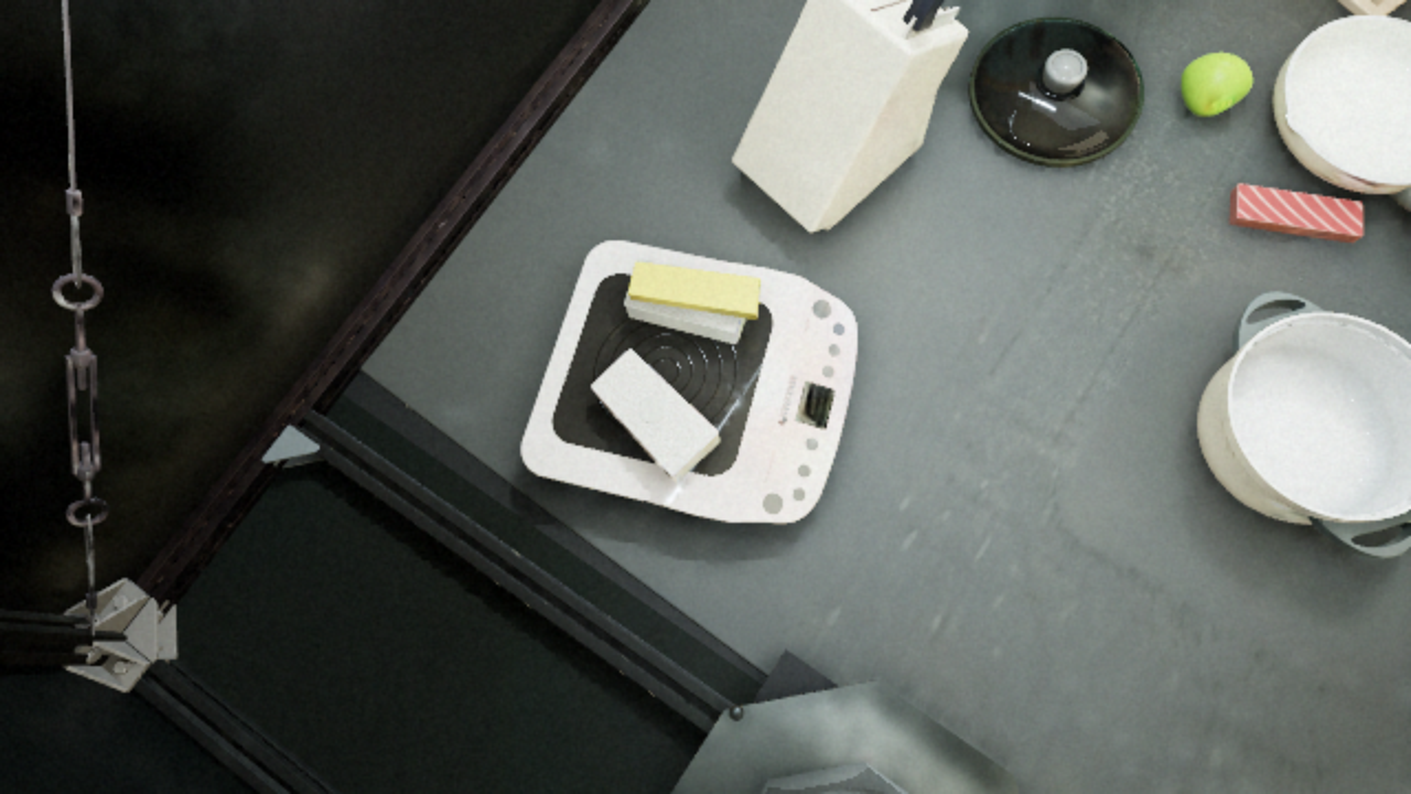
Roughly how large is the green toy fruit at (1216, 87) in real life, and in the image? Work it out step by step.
Real size ≈ 3.7 cm
Edge pixels: (1216, 52), (1216, 114)
Size in the image = 114 - 52 = 62 px
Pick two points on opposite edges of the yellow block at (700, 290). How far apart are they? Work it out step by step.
Real size ≈ 7.5 cm
Edge pixels: (630, 281), (758, 298)
Size in the image = √((758 - 630)² + (298 - 281)²) = 129 px
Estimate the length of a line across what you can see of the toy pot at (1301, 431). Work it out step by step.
Real size ≈ 12.0 cm
Edge pixels: (1284, 520), (1371, 322)
Size in the image = √((1371 - 1284)² + (520 - 322)²) = 216 px
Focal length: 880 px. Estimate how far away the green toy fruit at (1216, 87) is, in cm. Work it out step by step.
Depth = focal length × real size / size in the image = 880 × 3.7 / 62 = 52.5 cm
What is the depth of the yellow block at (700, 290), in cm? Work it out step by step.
Depth = focal length × real size / size in the image = 880 × 7.5 / 129 = 51.2 cm
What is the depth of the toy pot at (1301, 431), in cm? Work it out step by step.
Depth = focal length × real size / size in the image = 880 × 12.0 / 216 = 48.9 cm
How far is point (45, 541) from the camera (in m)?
0.461
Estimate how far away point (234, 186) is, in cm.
44.4
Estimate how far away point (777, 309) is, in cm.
53.8
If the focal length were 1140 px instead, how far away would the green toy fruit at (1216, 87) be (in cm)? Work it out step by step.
Depth = focal length × real size / size in the image = 1140 × 3.7 / 62 = 68.0 cm
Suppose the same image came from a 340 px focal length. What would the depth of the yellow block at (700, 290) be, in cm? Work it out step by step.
Depth = focal length × real size / size in the image = 340 × 7.5 / 129 = 19.8 cm
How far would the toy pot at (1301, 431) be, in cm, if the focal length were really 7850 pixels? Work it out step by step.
Depth = focal length × real size / size in the image = 7850 × 12.0 / 216 = 436.1 cm
